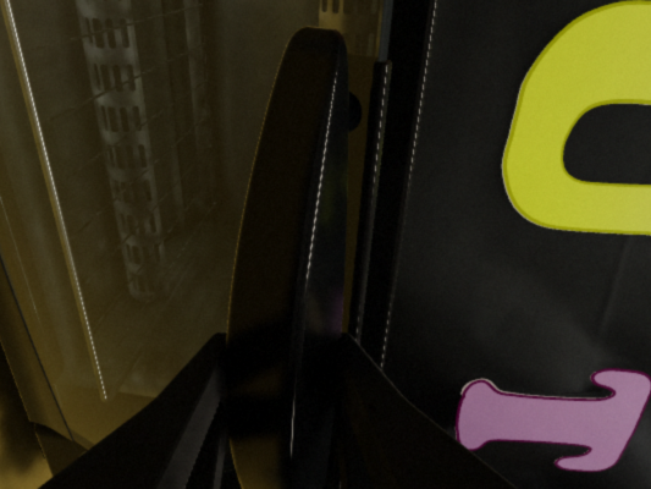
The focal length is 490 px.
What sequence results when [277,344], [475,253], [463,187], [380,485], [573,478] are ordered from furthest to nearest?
[573,478]
[475,253]
[463,187]
[277,344]
[380,485]

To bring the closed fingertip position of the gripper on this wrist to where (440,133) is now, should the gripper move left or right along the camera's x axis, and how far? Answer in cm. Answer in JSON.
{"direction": "right", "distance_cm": 15.2}

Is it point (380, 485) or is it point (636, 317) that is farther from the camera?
point (636, 317)

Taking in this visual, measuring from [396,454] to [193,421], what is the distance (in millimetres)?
31

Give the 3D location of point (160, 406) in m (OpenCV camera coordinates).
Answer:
(-0.026, 0.025, 0.076)

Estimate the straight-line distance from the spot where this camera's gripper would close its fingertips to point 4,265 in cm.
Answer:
15.0

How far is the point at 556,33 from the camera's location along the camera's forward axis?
56.9cm

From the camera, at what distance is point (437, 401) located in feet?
2.79

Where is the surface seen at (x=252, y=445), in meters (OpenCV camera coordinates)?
(-0.016, 0.043, 0.104)

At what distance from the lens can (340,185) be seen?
3.47 inches

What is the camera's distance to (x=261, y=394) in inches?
3.74

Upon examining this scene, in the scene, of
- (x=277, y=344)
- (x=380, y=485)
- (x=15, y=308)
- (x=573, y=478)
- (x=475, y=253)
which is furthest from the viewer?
(x=573, y=478)

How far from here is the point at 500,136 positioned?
63.0 centimetres

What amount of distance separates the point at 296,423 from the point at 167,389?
0.03 m

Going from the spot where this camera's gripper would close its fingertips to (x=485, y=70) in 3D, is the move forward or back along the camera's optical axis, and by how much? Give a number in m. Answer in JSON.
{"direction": "forward", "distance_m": 0.466}

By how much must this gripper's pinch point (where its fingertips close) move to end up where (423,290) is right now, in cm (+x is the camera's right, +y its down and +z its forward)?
(15.3, 4.2, 60.9)

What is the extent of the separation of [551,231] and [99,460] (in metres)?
0.73

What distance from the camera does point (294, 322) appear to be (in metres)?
0.09

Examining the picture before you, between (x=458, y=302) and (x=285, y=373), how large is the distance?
0.68 m

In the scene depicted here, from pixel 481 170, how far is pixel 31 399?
1.870 feet

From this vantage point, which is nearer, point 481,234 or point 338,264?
point 338,264

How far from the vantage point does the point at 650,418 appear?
82.5cm

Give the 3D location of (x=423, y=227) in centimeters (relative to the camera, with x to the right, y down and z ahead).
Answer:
(13.3, -2.3, 67.6)

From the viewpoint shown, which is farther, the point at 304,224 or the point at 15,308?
the point at 15,308

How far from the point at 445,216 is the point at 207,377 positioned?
24.31 inches

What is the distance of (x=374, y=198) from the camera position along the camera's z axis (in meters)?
0.10

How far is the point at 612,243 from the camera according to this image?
0.71 meters
